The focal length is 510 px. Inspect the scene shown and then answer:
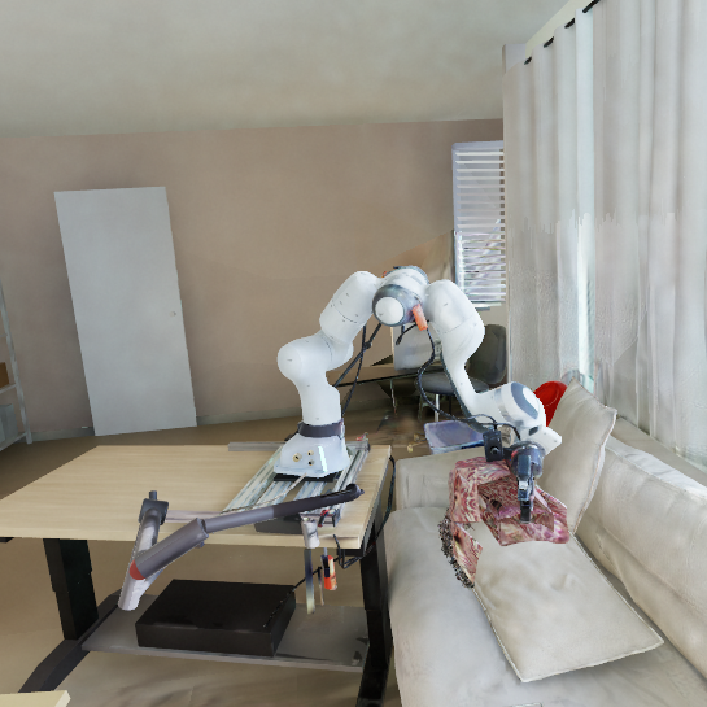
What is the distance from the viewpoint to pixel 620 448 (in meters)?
1.577

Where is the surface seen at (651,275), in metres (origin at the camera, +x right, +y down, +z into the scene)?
(0.991, -0.258, 1.662)

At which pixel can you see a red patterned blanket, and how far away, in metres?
(494, 484), 1.388 metres

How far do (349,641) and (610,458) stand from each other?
3.370 feet

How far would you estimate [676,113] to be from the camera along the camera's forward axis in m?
1.511

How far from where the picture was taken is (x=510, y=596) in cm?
138.1

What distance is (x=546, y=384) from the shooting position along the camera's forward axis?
6.711ft

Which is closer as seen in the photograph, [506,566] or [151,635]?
[506,566]

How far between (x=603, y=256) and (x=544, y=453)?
1104 mm

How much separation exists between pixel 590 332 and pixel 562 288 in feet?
0.849

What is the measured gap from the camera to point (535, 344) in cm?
270.2

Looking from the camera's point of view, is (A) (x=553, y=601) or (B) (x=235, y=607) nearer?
(A) (x=553, y=601)

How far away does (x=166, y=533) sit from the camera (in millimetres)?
1330

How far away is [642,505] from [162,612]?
1.567 meters

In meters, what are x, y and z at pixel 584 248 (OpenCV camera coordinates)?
(0.960, -0.436, 2.087)

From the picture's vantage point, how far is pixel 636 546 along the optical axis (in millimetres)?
1389

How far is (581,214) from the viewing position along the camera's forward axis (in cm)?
206.5
